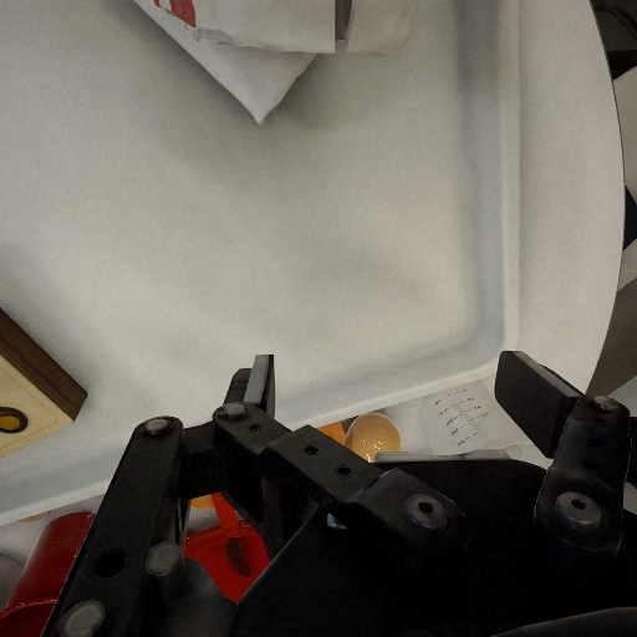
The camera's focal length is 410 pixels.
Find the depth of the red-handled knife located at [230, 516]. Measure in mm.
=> 350 mm
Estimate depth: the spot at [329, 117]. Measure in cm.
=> 24.5 cm
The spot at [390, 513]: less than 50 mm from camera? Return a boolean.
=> False
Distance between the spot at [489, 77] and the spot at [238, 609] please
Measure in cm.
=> 26.9 cm
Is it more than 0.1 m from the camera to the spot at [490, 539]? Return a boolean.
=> False
